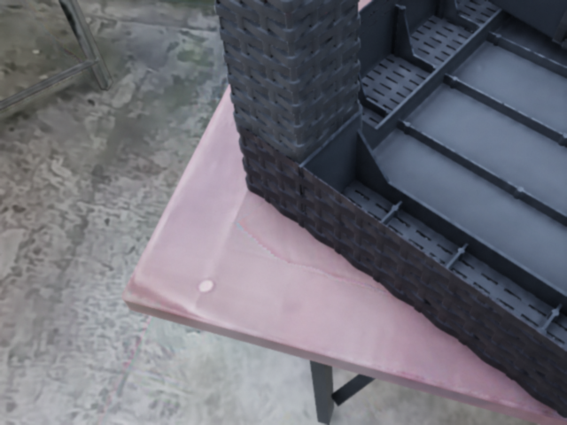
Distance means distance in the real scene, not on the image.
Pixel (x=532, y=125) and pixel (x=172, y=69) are 130.2cm apart.
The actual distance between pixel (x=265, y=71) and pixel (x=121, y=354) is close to 97.8cm.
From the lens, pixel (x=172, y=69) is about 164.3cm away.
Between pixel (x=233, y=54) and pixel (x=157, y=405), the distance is 92.7cm.
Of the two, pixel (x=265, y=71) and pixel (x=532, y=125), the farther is pixel (x=532, y=125).
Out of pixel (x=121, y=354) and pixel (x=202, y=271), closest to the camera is pixel (x=202, y=271).
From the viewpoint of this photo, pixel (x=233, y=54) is 36.1cm away.
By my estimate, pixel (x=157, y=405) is 113.8cm from the camera.
